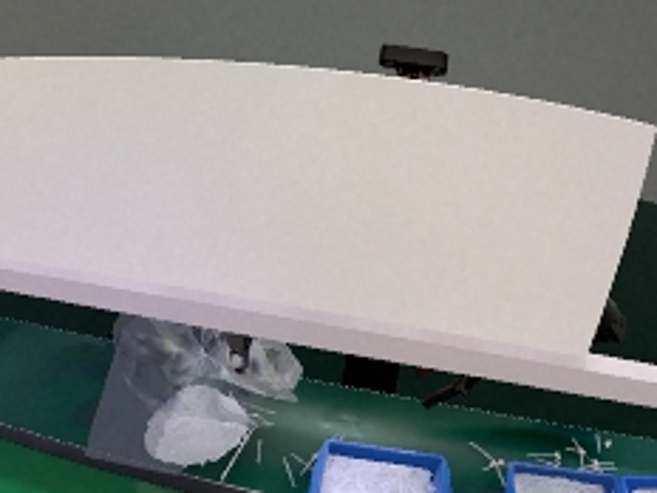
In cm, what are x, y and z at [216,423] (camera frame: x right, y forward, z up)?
(-20.5, 112.9, -32.7)

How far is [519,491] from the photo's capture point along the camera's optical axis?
111.0cm

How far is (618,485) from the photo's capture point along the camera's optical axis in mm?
1106

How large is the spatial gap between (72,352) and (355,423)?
71.1cm

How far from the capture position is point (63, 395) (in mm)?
1315

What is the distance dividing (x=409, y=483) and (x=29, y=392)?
866 mm

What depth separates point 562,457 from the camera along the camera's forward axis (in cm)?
127.7

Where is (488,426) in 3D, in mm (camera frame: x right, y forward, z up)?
(364, 1352, -393)

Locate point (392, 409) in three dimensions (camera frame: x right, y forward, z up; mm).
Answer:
(146, 1379, -360)

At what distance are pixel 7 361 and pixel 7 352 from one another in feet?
0.118

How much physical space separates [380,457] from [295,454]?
181 millimetres

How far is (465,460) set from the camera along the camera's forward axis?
1255 mm

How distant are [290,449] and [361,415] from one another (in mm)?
190

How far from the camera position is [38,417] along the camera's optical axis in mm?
1241

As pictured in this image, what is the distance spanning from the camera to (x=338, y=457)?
117.3 centimetres

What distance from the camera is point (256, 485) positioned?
1.149 metres

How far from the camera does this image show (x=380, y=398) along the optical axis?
1411 millimetres

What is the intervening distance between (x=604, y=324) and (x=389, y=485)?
22.30 inches
